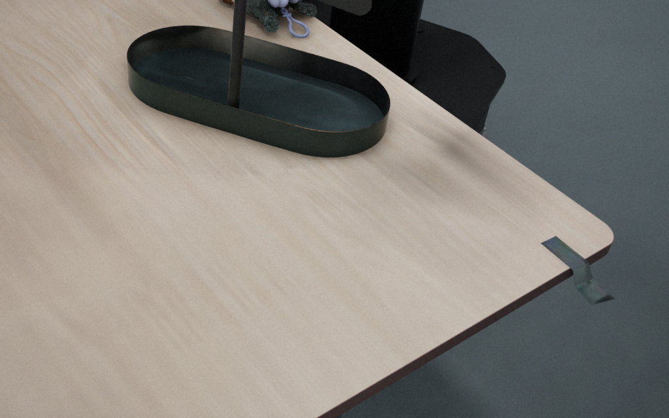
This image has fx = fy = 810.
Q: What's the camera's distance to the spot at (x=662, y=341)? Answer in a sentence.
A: Measured from the camera, the spot at (x=662, y=341) is 1601 millimeters away.
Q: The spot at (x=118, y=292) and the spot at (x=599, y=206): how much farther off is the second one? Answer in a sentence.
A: Behind the spot at (x=118, y=292), at a greater camera distance, sits the spot at (x=599, y=206), by 1266 millimeters.
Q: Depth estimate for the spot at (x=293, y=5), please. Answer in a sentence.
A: The scene depth at the spot at (x=293, y=5) is 1049 millimeters.
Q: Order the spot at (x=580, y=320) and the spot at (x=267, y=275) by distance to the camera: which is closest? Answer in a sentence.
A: Looking at the spot at (x=580, y=320) and the spot at (x=267, y=275), the camera sits closer to the spot at (x=267, y=275).
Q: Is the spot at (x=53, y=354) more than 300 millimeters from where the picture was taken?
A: Yes
